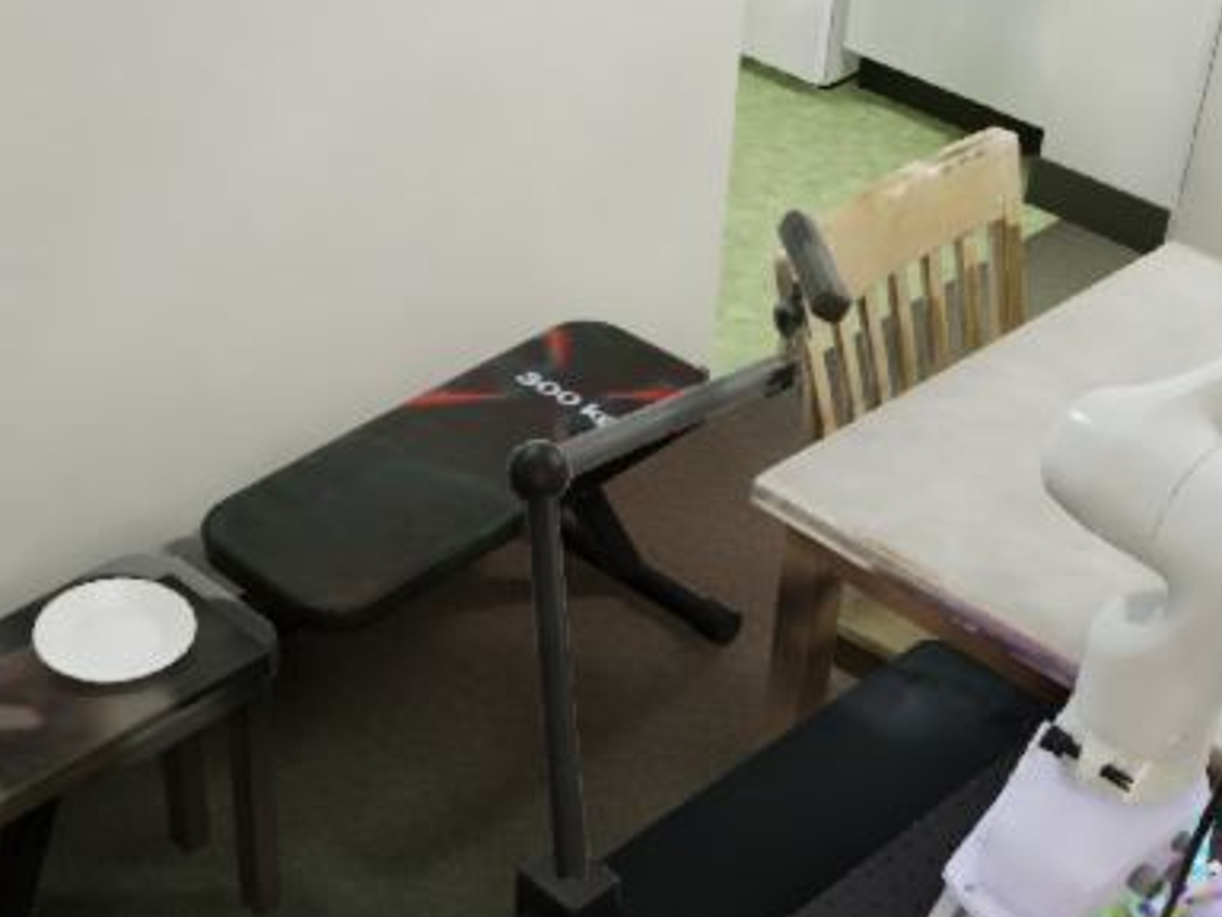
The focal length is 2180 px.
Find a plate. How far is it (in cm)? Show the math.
Pixel: (116, 635)
Opposite edges: (35, 630), (193, 630)
Apparent size = 193 - 35 = 158 px
Actual size ≈ 18.4 cm
Depth = focal length · actual size / apparent size = 2180 · 18.4 / 158 = 253.9 cm
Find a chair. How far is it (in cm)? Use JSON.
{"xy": [918, 211], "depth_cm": 250.7}
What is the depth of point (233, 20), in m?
2.580
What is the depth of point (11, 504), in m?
2.695
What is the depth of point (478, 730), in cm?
308.0
